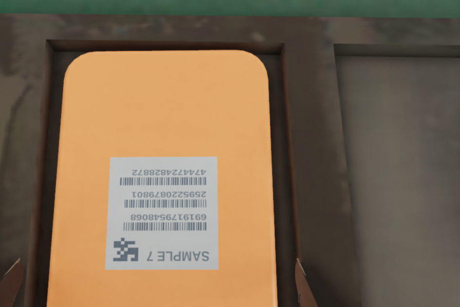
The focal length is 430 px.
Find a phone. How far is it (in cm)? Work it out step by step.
Location: (187, 139)
Edge pixels: (54, 210), (273, 210)
Apparent span = 273 − 54 = 219 px
Actual span ≈ 7.6 cm
Distance = focal length × actual span ÷ apparent span = 430 × 7.6 ÷ 219 = 14.9 cm
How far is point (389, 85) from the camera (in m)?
0.17
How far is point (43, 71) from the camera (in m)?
0.16
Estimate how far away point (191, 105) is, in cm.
15.8
